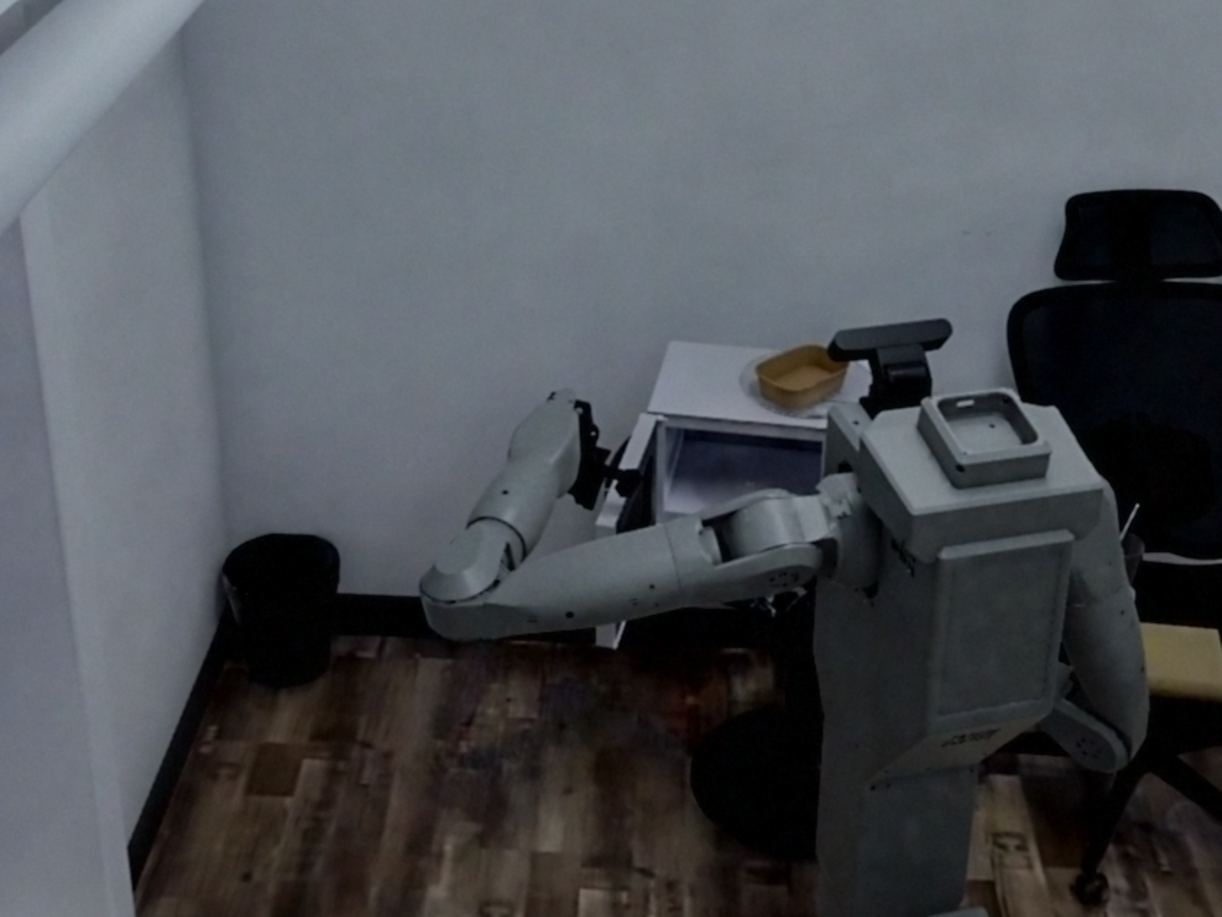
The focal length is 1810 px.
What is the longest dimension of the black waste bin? 0.34m
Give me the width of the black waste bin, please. 0.22m
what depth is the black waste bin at 4.12m
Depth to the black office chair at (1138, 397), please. 3.60m
